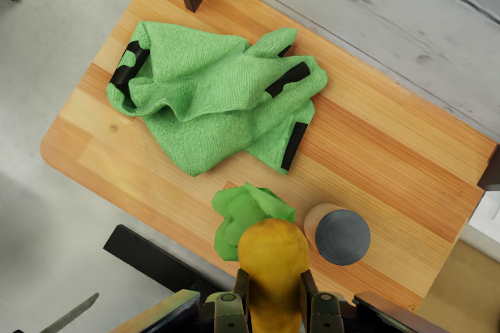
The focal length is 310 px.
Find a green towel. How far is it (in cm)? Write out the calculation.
Position in the image: (266, 110)
Edges: (107, 95), (313, 105)
Apparent span = sqrt((313 - 107)**2 + (105 - 95)**2) = 206 px
Physical span ~ 18.6 cm
Depth = focal length * physical span / apparent span = 310 * 18.6 / 206 = 28.0 cm
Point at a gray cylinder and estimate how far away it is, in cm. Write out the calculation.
Position in the image: (336, 244)
Edges: (316, 250), (359, 214)
Apparent span = sqrt((359 - 316)**2 + (250 - 214)**2) = 56 px
Physical span ~ 4.3 cm
Depth = focal length * physical span / apparent span = 310 * 4.3 / 56 = 23.8 cm
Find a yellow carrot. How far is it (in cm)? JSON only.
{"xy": [253, 220], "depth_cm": 20.2}
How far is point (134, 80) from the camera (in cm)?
27.8
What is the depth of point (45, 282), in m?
0.85
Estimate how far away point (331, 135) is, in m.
0.30
